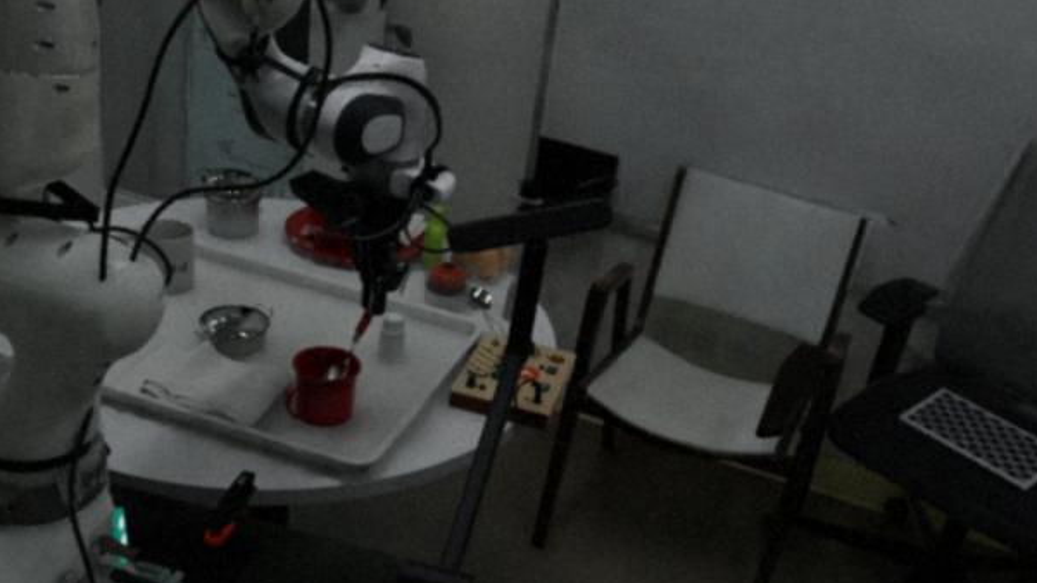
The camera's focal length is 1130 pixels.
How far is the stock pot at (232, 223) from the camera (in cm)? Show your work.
Real size ~ 8.9 cm
Opposite edges: (205, 215), (258, 219)
Size in pixels = sqrt((258 - 205)**2 + (219 - 215)**2) = 53 px
Distance from the camera = focal length * real size / size in pixels = 1130 * 8.9 / 53 = 189.8 cm
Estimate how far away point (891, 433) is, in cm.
225.0
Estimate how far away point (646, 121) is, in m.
2.624
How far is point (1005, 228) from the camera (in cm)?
237.8
